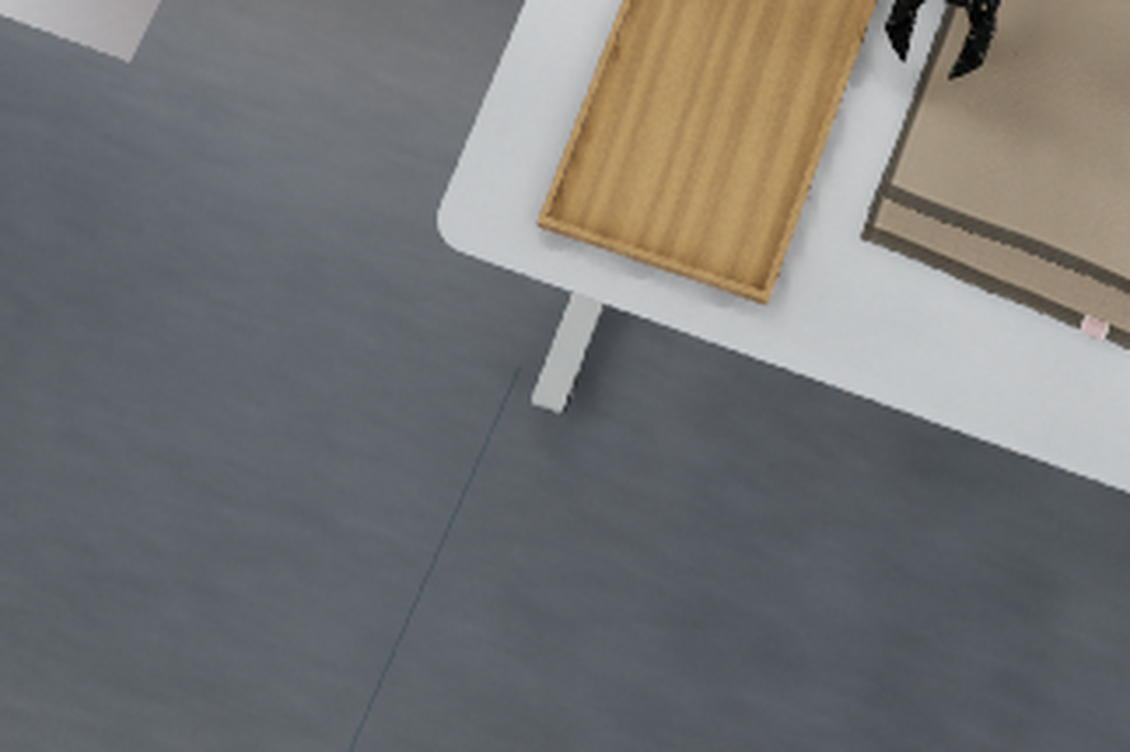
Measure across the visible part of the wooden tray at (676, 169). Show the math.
Physical size ≈ 24.3 cm
Edges: (626, 16), (835, 91)
Apparent size = √((835 - 626)² + (91 - 16)²) = 222 px
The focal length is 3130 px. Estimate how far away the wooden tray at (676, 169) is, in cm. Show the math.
Depth = focal length × physical size / apparent size = 3130 × 24.3 / 222 = 342.6 cm
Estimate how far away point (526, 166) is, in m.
3.368
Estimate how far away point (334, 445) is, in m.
4.046
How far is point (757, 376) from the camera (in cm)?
413.5
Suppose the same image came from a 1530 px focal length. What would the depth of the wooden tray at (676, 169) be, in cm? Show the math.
Depth = focal length × physical size / apparent size = 1530 × 24.3 / 222 = 167.5 cm
